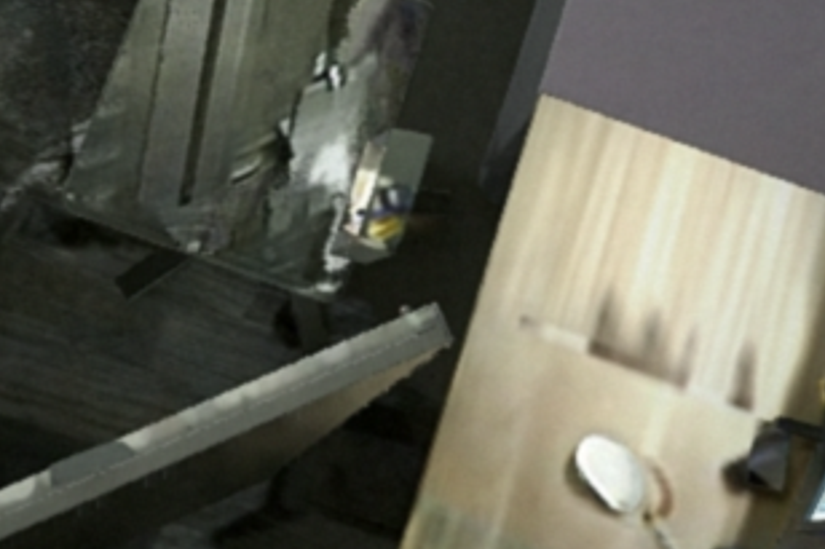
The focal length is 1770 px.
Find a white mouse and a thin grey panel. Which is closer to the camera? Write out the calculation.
White mouse: at (606, 483), depth ≈ 211.8 cm
Thin grey panel: at (143, 464), depth ≈ 109.3 cm
Compare the depths: 109.3 < 211.8
Closer to the camera: thin grey panel
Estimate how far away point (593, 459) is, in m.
2.126
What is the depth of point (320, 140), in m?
2.477
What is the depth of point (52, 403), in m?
2.802
